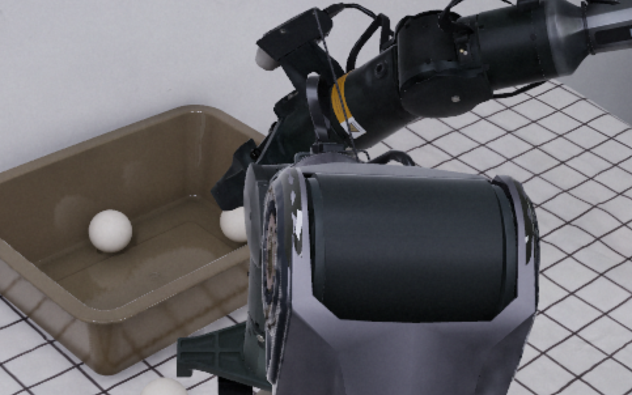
[request] Is it pixel (560, 382) or pixel (414, 393) that's farther from the camera?
A: pixel (414, 393) B: pixel (560, 382)
[reply] B
[request] Pixel (247, 156) nearer to the lens than pixel (210, 249)?
A: Yes B: No
[reply] A
[request] Farther one, pixel (152, 41) or pixel (90, 322)?
A: pixel (90, 322) B: pixel (152, 41)
[reply] B
[request] distance camera pixel (610, 263)
A: 12.2 cm B: 26.6 cm C: 58.0 cm D: 126.2 cm
[reply] D
[request] How far off is pixel (610, 263) from pixel (210, 249)?
A: 40.0 cm B: 65.8 cm
[reply] A
